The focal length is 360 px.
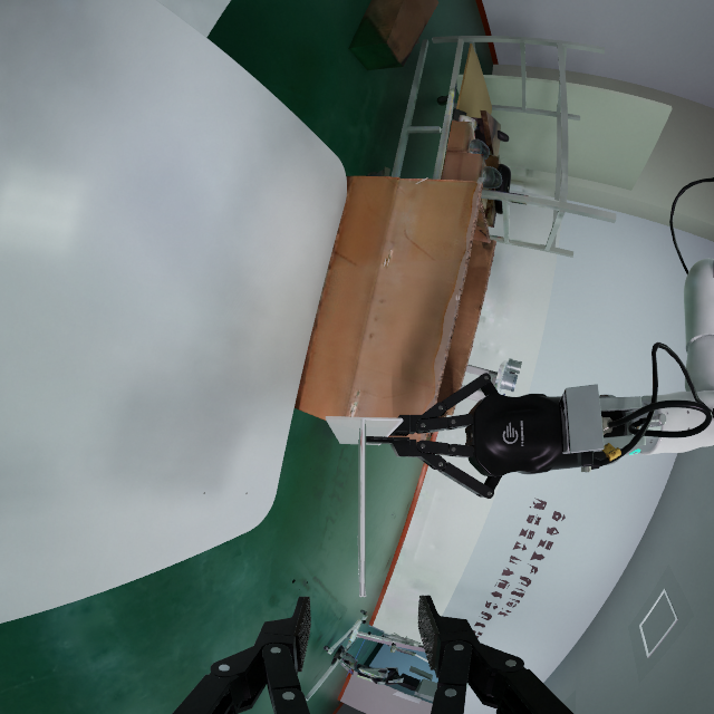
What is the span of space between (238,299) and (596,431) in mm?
370

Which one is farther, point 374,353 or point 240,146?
point 374,353

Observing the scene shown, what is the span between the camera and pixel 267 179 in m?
0.375

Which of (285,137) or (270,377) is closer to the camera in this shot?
(285,137)

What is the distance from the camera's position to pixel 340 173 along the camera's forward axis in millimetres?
498

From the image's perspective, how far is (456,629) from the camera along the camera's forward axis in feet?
0.371

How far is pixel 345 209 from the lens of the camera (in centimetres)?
53.8

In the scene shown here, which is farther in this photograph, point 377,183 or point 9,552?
point 377,183

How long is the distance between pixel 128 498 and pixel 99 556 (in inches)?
3.09

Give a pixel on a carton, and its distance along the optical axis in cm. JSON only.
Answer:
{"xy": [462, 143], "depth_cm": 151.3}

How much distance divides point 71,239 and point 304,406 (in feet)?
1.377

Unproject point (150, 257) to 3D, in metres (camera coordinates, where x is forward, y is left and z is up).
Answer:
(0.278, 0.185, 0.089)

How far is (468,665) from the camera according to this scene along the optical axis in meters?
0.089

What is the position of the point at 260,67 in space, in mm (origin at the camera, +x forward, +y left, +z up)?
(1022, 365, 1096)

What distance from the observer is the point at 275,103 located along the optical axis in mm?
342

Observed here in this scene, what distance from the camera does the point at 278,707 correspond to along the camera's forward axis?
69mm

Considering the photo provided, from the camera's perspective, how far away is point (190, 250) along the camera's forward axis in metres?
0.315

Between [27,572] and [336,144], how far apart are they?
1.884 metres
